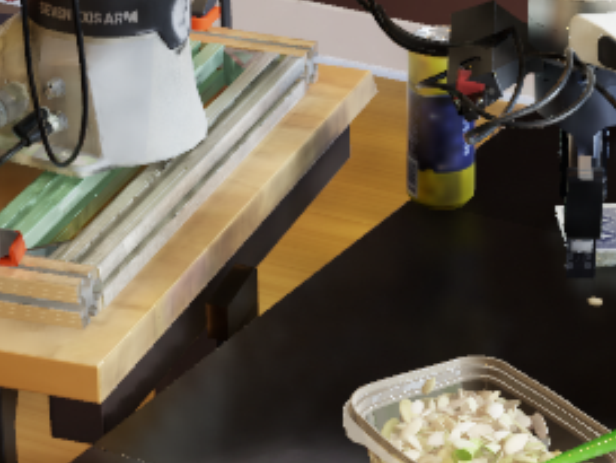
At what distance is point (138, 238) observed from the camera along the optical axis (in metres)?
2.197

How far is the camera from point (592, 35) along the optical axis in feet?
6.650

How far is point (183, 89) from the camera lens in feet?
7.523

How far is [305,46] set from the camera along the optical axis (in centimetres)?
252.2

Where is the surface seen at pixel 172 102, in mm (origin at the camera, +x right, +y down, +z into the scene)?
(-107, -102, 2282)

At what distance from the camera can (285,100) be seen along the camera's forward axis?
8.112 ft

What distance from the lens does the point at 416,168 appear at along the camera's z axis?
94.17 inches

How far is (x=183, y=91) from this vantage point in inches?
90.28

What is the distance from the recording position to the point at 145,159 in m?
2.276

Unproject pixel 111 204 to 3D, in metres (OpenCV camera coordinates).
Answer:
(-0.152, -0.021, 2.229)

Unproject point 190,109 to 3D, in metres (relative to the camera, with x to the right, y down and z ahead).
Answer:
(-0.094, -0.098, 2.304)

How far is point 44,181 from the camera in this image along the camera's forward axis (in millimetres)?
2268
